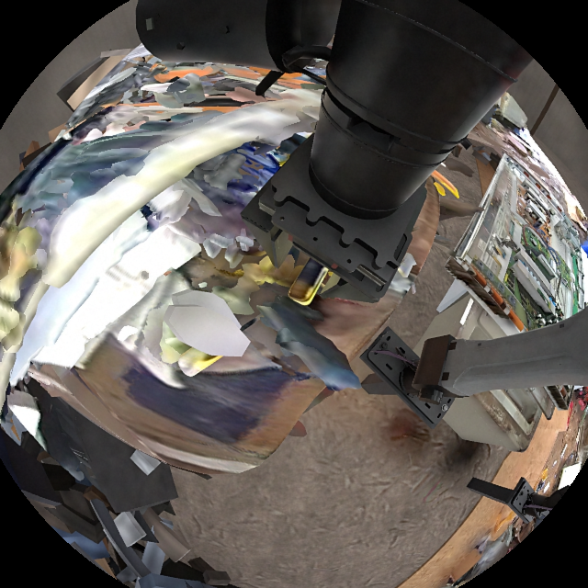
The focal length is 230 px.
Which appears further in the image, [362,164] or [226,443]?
[226,443]

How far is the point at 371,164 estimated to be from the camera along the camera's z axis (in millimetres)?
71

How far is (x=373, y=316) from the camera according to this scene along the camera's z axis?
218 mm

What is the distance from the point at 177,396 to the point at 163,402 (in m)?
0.018

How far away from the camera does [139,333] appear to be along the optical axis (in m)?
0.207

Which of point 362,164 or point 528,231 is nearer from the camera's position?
point 362,164

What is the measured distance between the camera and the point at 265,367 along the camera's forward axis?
198 mm

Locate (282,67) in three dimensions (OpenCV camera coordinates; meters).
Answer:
(-0.004, -0.078, 0.053)

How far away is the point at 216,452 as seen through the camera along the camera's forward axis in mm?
165

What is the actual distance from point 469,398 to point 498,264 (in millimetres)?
348

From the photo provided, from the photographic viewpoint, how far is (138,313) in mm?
217

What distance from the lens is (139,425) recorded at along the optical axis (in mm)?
168

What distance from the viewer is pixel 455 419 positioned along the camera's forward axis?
493mm

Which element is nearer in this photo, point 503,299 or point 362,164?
point 362,164

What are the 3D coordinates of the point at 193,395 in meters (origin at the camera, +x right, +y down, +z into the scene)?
(-0.093, 0.093, 0.186)

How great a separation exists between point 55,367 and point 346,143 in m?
0.389

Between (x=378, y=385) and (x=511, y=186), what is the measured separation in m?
0.988
